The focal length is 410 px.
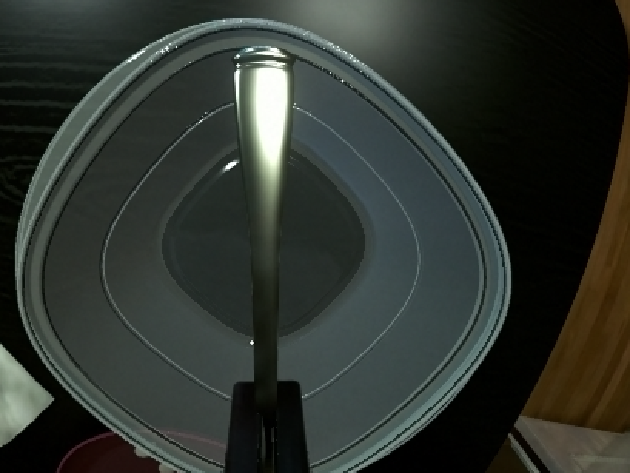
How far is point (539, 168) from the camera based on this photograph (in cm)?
22.1

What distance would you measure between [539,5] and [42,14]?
0.940ft

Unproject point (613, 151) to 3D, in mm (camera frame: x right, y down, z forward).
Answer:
(204, -60, 225)

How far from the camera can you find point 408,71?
201 millimetres

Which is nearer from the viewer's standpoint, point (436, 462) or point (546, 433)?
point (436, 462)

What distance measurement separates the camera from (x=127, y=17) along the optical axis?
0.579 feet

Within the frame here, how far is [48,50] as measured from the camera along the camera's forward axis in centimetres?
17.3

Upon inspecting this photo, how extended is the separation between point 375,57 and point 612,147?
0.571 ft

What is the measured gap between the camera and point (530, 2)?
19.8 cm

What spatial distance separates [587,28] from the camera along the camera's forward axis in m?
0.205

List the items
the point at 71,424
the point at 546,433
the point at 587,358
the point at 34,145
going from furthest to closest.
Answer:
1. the point at 587,358
2. the point at 546,433
3. the point at 71,424
4. the point at 34,145

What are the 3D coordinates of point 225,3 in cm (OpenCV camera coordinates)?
(-4.2, -11.8, 18.2)

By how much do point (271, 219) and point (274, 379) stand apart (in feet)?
0.113

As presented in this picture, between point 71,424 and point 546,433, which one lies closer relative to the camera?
point 71,424

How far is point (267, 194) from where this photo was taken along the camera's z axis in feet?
0.265

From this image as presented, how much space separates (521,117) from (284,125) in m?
0.189

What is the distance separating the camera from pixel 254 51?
0.256 feet

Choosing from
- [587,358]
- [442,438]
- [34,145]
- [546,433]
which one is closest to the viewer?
[34,145]

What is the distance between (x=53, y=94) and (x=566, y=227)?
12.28 inches

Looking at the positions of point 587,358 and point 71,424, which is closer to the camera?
point 71,424

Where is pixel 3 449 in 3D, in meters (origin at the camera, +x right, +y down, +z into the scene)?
(-0.238, 0.165, 0.222)

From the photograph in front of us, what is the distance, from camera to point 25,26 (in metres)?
0.167

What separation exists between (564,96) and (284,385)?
236 mm
